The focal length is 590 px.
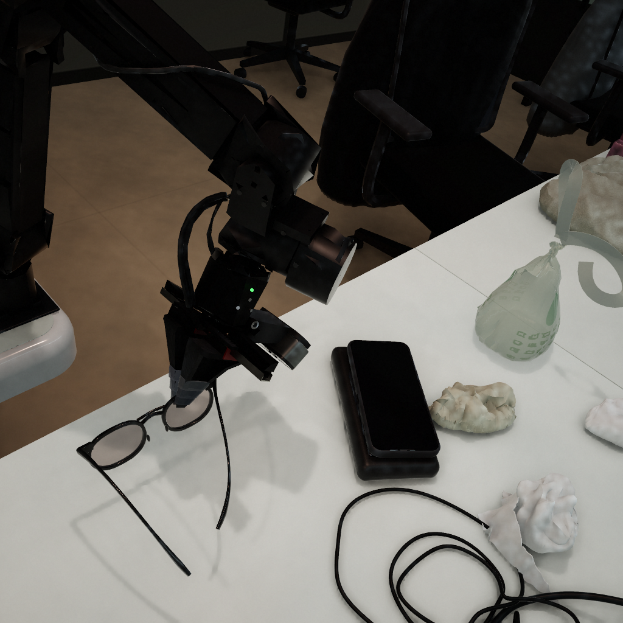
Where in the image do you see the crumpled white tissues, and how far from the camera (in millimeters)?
(545, 505), 567 millimeters

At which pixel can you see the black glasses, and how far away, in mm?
(114, 455), 535 mm

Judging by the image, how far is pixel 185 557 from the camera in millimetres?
536

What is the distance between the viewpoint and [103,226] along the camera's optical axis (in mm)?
2091

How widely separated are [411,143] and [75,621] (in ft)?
5.259

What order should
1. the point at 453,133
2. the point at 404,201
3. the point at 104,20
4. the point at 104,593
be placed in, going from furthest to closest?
1. the point at 453,133
2. the point at 404,201
3. the point at 104,593
4. the point at 104,20

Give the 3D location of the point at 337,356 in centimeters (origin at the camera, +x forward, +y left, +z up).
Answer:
(72.6, -3.2, -5.5)

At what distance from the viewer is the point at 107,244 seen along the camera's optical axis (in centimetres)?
202.0

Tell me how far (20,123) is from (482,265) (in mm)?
699

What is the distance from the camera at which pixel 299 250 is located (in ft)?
1.625

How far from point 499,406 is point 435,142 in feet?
4.296

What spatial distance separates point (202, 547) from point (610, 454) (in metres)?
0.491

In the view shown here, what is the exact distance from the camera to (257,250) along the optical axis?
1.661 ft

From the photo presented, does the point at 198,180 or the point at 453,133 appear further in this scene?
the point at 198,180

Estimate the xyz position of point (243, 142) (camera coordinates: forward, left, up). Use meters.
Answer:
(0.448, 0.052, 0.129)

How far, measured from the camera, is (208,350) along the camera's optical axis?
1.673 feet

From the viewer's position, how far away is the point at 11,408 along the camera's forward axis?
148.0 centimetres

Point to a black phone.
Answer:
(392, 389)

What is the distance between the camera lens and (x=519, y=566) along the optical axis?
57.0cm

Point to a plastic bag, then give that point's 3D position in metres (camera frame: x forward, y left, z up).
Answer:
(532,297), at (0.748, -0.281, 0.018)

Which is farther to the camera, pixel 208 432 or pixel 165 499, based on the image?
pixel 208 432
